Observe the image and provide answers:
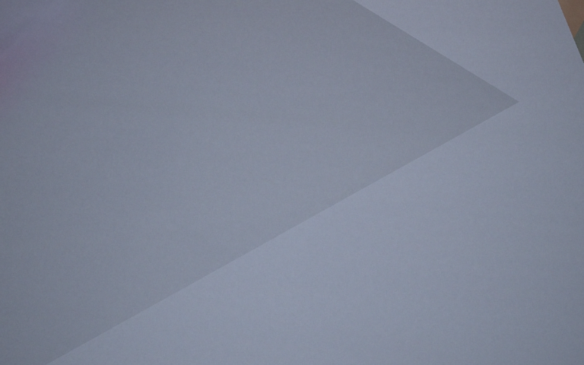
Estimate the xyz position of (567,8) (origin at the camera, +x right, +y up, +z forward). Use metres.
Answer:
(0.296, 0.187, 0.624)

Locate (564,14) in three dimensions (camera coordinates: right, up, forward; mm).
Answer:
(295, 182, 628)

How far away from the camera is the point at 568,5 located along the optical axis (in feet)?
2.04

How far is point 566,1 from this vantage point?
0.62 m

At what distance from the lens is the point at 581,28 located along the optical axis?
1.64 m

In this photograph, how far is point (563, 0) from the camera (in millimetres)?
619

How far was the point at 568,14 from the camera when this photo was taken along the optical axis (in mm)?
628

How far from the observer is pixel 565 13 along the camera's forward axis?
62.8 cm

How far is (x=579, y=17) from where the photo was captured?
63.1 cm

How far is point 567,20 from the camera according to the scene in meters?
0.63

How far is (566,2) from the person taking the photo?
0.62 metres

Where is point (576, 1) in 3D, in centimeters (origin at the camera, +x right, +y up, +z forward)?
(30.3, 19.2, 61.8)
